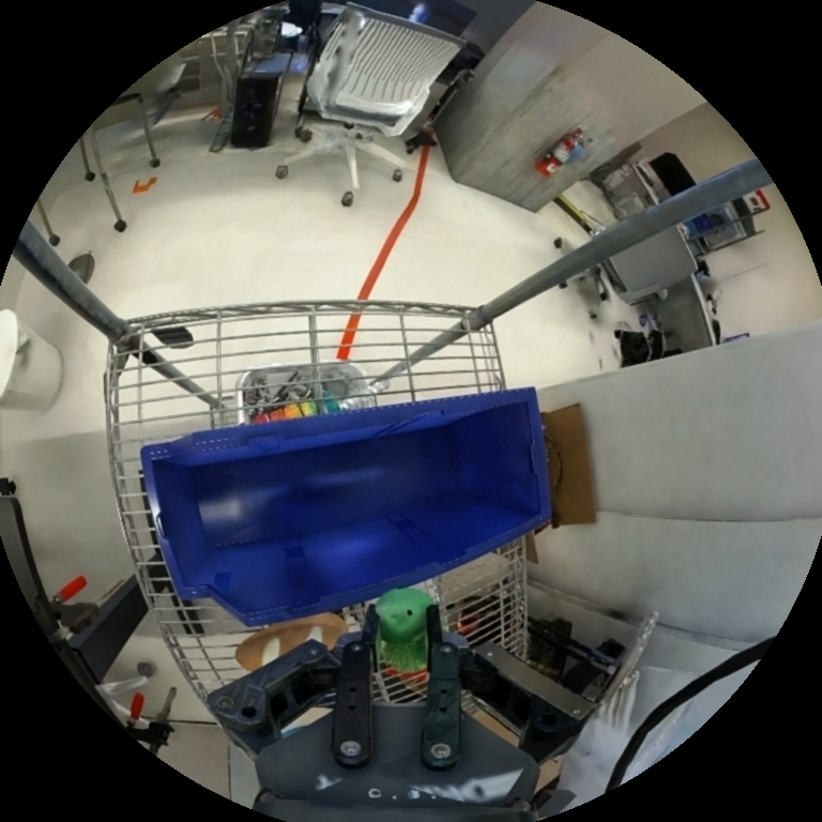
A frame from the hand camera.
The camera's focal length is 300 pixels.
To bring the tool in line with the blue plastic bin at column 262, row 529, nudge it left.
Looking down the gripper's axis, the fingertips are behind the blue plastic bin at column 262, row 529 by 0.129 m.
